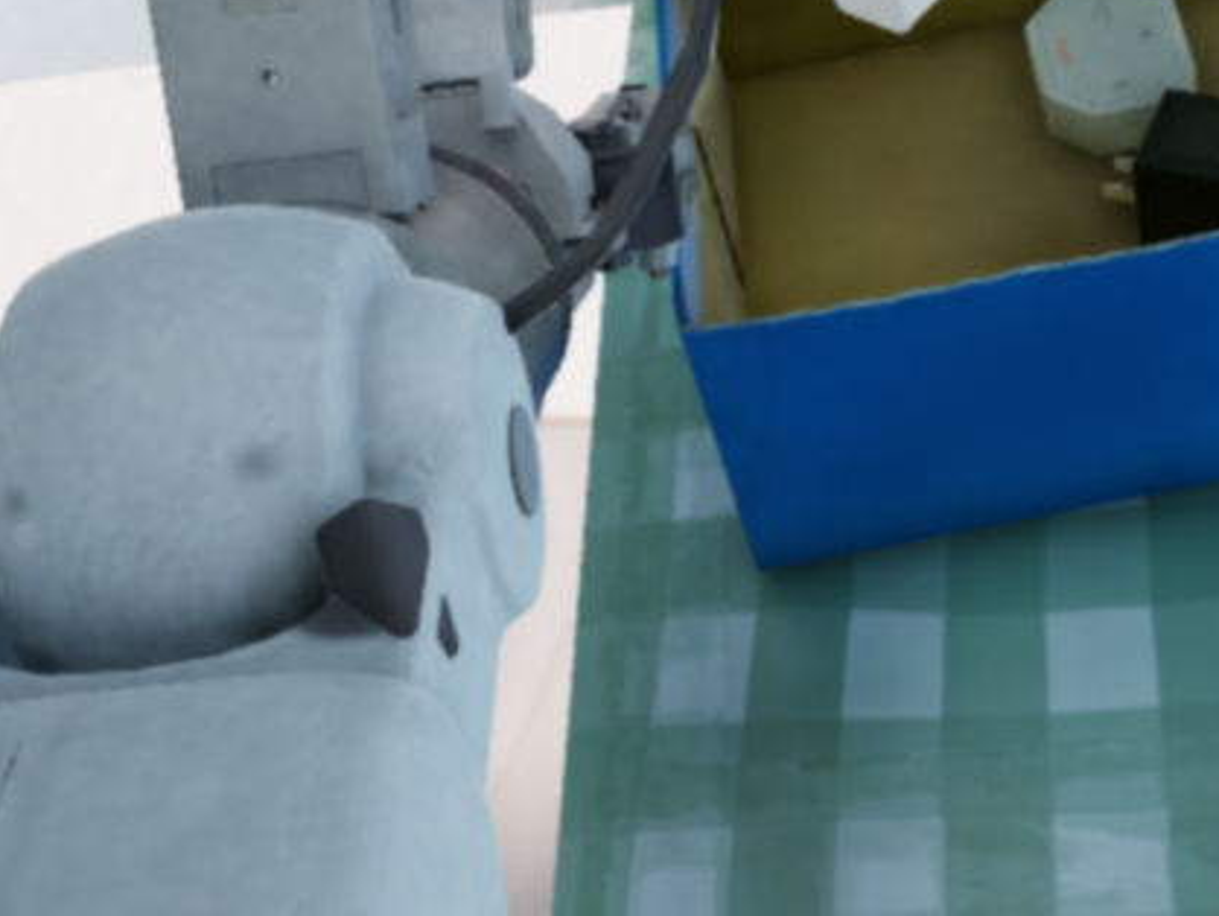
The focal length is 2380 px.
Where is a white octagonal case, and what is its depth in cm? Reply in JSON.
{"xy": [1097, 88], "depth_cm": 81.7}
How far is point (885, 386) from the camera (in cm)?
67.6
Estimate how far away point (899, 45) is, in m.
0.883
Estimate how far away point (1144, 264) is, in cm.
64.4
